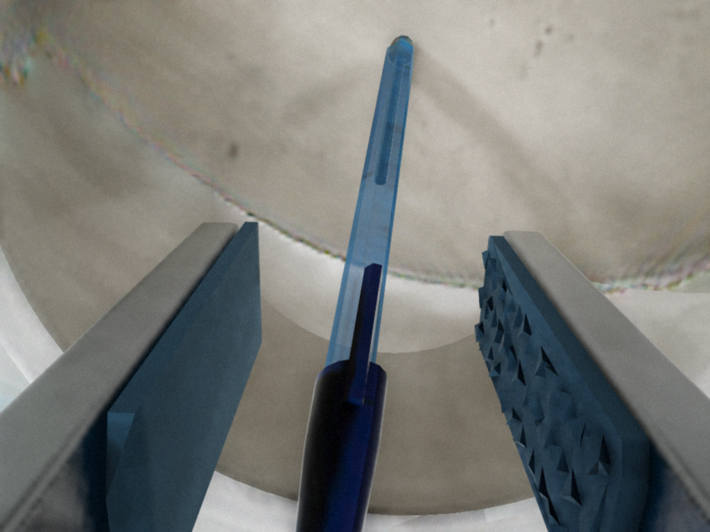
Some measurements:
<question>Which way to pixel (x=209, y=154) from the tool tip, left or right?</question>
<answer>Looks like left.</answer>
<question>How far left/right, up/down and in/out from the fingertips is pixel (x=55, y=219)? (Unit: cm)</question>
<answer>Travel 6.4cm left, 0.2cm up and 3.1cm forward.</answer>
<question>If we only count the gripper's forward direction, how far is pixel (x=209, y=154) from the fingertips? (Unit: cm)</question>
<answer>8.5cm forward.</answer>
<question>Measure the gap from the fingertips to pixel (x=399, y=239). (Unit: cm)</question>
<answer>8.9cm.</answer>
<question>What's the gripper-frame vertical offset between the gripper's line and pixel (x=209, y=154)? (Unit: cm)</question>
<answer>Moving 0.7cm up aligns it.</answer>
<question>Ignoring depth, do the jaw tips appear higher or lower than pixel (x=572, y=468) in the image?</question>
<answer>The jaw tips are higher in the image.</answer>
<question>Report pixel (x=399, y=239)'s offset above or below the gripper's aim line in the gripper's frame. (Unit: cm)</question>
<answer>Go 1.9cm down.</answer>
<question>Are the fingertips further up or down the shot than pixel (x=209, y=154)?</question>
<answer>The fingertips are further down in the shot.</answer>
